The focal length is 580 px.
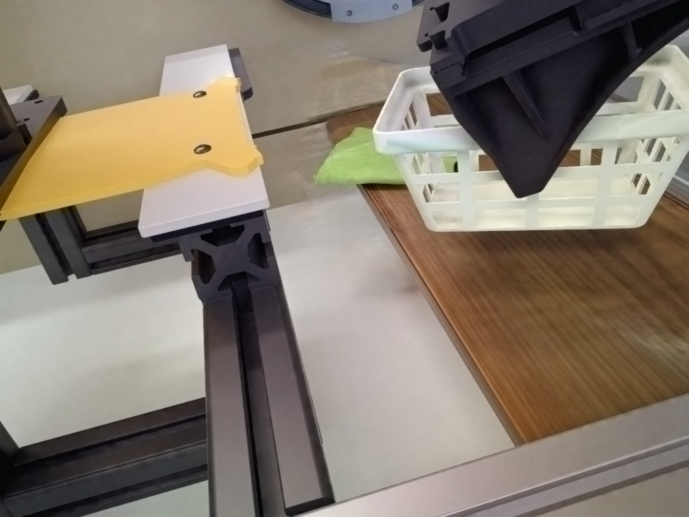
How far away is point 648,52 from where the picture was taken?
18.8cm

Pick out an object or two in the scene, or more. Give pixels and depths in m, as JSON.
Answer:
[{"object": "white plastic basket", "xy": [582, 209], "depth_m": 0.299}]

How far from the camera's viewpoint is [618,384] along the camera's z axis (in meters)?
0.245

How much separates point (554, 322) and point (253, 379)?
147mm

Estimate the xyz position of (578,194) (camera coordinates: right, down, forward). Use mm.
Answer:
(126, -34, 312)

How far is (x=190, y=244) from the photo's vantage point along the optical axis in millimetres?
259

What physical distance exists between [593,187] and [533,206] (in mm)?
59

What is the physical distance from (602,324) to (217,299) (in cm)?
18.5

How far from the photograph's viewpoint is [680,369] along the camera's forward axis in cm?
24.7

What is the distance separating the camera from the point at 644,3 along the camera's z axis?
169mm

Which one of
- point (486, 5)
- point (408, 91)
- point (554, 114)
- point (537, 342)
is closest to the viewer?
point (486, 5)

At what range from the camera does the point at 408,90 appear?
1.107 feet

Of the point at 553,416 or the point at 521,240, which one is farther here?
the point at 521,240

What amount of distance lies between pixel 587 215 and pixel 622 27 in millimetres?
123

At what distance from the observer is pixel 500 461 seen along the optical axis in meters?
0.181

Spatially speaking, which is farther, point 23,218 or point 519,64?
point 23,218

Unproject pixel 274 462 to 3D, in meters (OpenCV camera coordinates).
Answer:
(-0.025, 0.074, 0.208)

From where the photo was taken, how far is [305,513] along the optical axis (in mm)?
176
